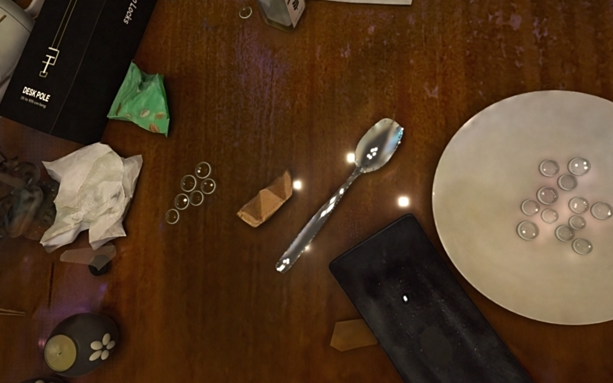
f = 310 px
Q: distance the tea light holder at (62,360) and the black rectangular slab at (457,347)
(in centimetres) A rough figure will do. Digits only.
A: 41
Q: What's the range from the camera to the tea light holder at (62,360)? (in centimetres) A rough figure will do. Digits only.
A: 33
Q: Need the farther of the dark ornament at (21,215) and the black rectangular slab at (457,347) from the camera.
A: dark ornament
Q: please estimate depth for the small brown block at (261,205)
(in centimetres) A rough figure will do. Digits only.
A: 35
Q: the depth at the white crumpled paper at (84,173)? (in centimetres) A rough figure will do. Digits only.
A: 37
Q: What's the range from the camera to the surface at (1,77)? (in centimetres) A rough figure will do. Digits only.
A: 37
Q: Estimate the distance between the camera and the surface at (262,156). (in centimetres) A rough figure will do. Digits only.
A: 37
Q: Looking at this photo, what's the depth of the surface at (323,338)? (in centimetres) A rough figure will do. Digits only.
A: 34
